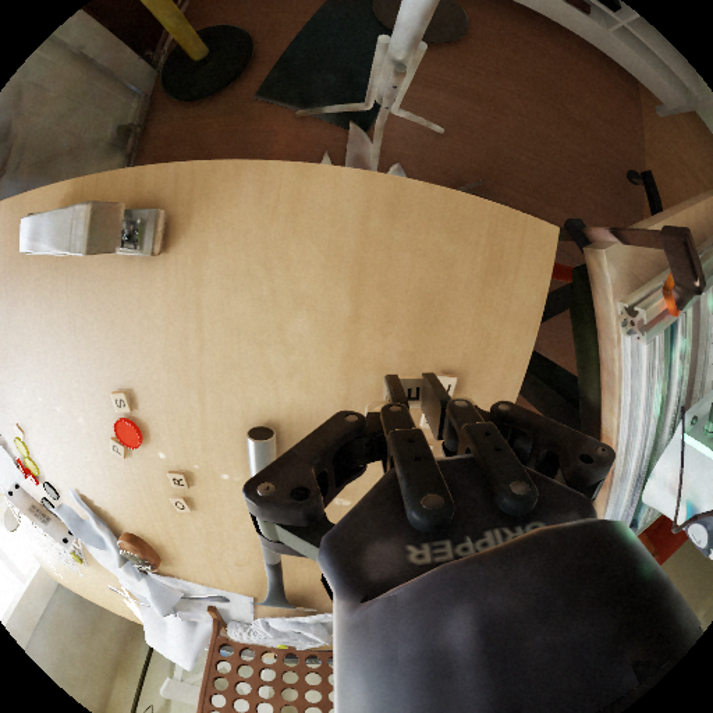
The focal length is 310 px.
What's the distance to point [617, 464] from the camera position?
Approximately 11.5 in.

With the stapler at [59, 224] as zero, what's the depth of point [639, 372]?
Approximately 4.3 in.

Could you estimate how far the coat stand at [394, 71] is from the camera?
Approximately 11.9 in.

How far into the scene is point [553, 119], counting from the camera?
Approximately 28.5 in.

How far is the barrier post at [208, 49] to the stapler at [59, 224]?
Approximately 42.0 in.

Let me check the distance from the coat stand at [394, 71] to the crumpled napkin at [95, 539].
Approximately 31.0 in.

